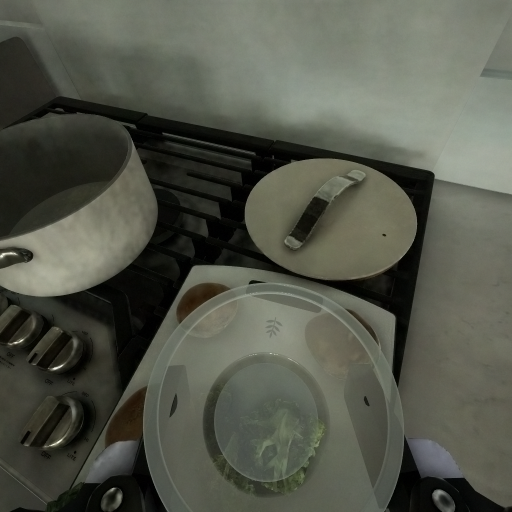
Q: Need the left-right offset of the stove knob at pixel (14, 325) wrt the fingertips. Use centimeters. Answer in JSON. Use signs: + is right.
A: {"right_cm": -25.8}
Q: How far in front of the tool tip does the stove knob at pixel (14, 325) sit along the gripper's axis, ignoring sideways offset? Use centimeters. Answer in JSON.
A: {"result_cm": 15.5}
